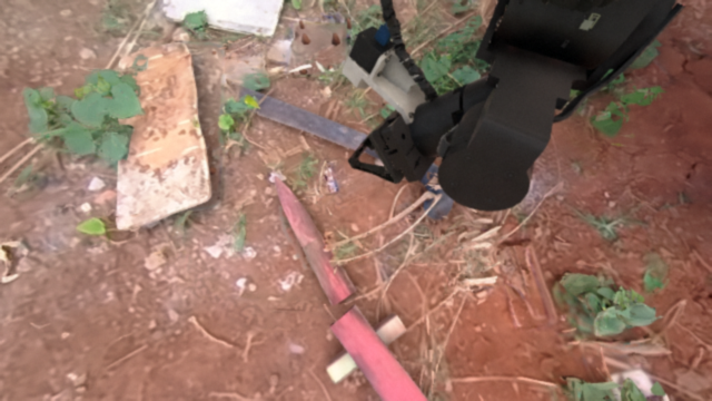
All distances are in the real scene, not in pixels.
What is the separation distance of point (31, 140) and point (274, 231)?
45.9 centimetres

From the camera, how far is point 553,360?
0.359m

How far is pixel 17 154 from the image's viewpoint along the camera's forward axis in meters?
0.450

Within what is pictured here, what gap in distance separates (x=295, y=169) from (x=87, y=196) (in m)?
0.332

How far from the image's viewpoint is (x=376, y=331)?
0.338m

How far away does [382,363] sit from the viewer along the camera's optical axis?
1.029 feet

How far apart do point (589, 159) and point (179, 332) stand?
0.666 m

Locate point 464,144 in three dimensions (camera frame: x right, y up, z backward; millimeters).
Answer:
(69, 36, -172)

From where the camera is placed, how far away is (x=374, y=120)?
1.630 ft

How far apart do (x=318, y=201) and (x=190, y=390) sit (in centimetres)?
29.8

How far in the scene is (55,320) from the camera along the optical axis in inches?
14.08

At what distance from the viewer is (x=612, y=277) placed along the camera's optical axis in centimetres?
38.1

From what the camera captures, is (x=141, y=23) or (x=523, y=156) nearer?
(x=523, y=156)

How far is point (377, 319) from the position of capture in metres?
0.381

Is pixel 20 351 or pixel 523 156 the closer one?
pixel 523 156

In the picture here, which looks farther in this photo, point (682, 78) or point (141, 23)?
point (141, 23)

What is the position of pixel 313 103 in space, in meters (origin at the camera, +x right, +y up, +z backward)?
(-0.081, 0.185, -0.516)
